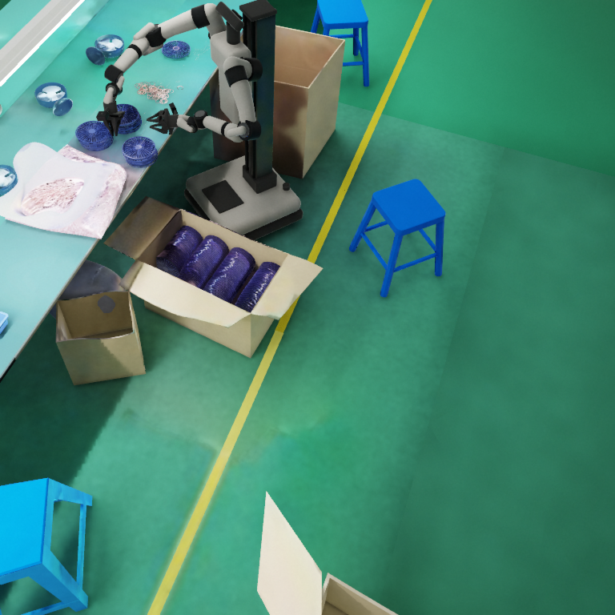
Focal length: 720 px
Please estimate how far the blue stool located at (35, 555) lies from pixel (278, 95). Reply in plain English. Just about 2.5 metres.
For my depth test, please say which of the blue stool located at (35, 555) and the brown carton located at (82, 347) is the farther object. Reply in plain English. That would be the brown carton.
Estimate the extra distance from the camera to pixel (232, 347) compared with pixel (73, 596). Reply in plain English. Looks like 0.8 metres.
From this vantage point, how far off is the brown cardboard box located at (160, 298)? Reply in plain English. The camera is 3.2 metres from the brown cardboard box located at (160, 298).
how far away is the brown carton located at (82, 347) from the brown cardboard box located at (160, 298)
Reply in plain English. That's roughly 0.4 metres.
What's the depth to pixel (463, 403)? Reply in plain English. 3.4 metres from the camera.
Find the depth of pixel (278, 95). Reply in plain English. Maybe 3.8 metres.
